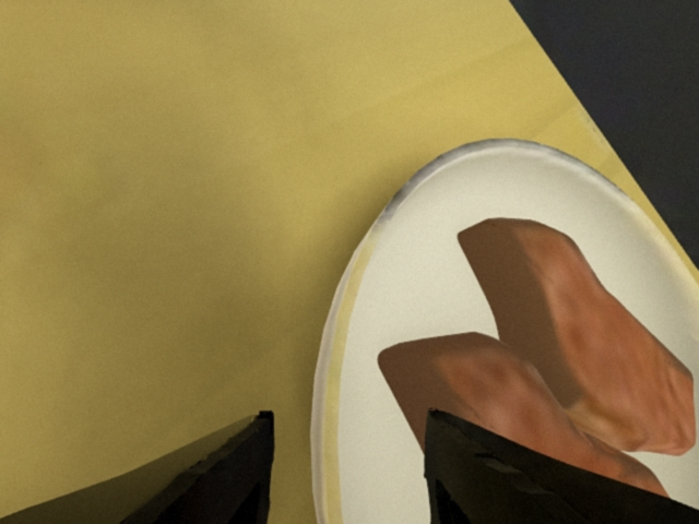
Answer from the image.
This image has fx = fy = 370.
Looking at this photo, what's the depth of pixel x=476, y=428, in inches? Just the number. 2.5
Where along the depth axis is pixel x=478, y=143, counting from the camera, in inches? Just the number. 5.2
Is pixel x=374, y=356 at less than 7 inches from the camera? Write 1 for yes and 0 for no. 1
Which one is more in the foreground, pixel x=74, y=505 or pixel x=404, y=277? pixel x=74, y=505
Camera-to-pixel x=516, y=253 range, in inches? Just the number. 5.4
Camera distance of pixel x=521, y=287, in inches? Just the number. 5.4
